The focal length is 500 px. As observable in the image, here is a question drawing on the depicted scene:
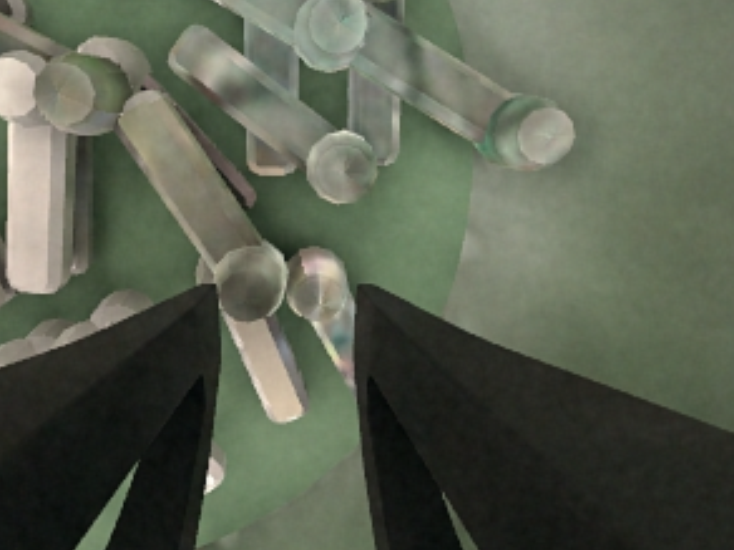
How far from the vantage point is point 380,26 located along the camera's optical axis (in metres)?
0.084

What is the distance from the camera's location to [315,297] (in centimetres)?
10.4

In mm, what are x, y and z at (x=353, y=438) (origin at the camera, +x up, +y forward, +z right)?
(-40, 138, -6)

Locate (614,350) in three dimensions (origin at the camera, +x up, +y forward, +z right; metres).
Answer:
(-0.012, 0.104, 0.043)

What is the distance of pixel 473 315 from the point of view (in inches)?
4.97

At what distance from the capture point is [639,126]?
92mm

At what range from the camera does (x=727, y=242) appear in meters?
0.087

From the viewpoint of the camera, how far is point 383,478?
2.60 inches

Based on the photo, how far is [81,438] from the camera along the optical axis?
3.2cm

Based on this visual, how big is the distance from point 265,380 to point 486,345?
8.4 cm

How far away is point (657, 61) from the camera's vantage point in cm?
8.6

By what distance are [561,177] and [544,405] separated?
81 millimetres

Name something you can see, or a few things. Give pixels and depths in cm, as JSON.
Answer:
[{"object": "knobbed block", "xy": [142, 124], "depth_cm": 8.3}]

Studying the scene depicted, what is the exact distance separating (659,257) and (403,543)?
6.6 centimetres

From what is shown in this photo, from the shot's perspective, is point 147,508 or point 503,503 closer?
point 503,503

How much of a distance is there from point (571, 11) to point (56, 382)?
99 mm
